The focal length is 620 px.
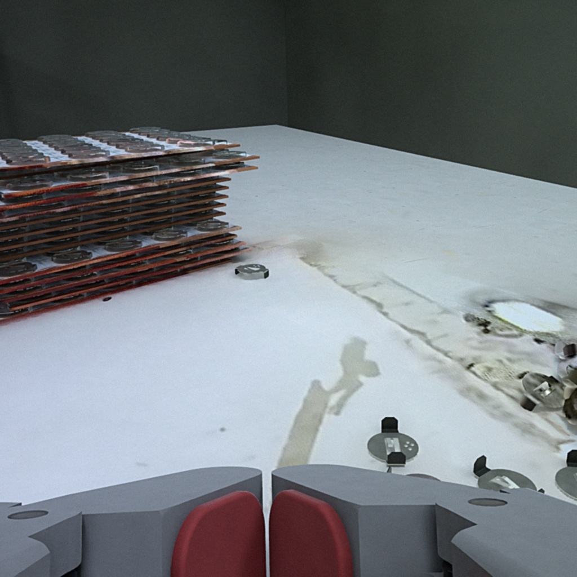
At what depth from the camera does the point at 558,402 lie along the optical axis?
0.230m

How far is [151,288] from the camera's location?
36.8 centimetres

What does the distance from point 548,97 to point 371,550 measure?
187.9 centimetres

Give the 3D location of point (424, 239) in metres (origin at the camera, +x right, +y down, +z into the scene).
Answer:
(0.097, -0.035, 0.443)

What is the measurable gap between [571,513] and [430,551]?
0.024 m

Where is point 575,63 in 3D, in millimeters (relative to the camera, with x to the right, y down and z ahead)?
(758, -594, 1641)

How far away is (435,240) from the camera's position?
43.9 centimetres

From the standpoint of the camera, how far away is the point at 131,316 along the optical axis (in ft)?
1.074

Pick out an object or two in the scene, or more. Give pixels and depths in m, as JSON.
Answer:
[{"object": "filled board", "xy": [12, 152], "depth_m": 0.339}]

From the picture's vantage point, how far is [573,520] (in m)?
0.085

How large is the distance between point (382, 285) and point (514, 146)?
5.625 feet

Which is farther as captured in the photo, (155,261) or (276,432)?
(155,261)

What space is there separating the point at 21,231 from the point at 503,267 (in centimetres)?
28.1

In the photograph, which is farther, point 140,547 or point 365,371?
point 365,371

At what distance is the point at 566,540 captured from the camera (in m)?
0.076

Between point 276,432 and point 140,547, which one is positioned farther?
point 276,432

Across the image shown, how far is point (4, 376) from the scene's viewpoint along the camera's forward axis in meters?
0.269

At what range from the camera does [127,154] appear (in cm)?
33.2
